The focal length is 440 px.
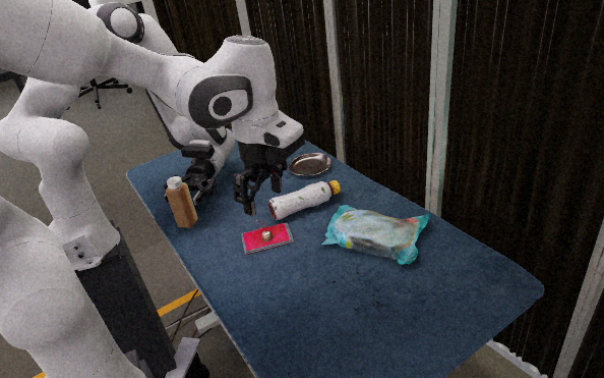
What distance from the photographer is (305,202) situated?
4.011 feet

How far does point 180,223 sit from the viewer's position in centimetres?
124.4

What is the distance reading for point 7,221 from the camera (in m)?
0.597

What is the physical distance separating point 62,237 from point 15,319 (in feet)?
2.070

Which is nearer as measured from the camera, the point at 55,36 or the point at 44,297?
the point at 55,36

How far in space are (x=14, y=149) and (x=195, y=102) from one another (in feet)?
1.931

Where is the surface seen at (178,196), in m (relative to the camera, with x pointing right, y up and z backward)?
(-0.333, -0.018, -1.184)

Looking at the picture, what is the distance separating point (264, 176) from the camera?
86.8cm

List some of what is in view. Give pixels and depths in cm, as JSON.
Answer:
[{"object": "flat red rectangle", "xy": [283, 233], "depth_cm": 117.3}, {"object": "silver metal plate", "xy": [320, 160], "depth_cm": 145.8}, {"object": "orange bottle", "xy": [177, 198], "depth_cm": 118.9}, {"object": "white bottle", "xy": [309, 198], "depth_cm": 122.3}]

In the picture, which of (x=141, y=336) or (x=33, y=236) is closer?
(x=33, y=236)

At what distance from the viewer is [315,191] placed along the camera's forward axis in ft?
4.028

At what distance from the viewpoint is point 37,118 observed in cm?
99.8

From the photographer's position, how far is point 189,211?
1228mm

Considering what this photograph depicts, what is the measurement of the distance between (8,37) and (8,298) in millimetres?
312

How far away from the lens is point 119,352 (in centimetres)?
78.5

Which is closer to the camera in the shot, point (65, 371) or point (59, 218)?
point (65, 371)

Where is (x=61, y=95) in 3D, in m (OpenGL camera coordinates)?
(-0.556, 0.217, -1.006)

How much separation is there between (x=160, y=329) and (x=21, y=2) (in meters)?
1.140
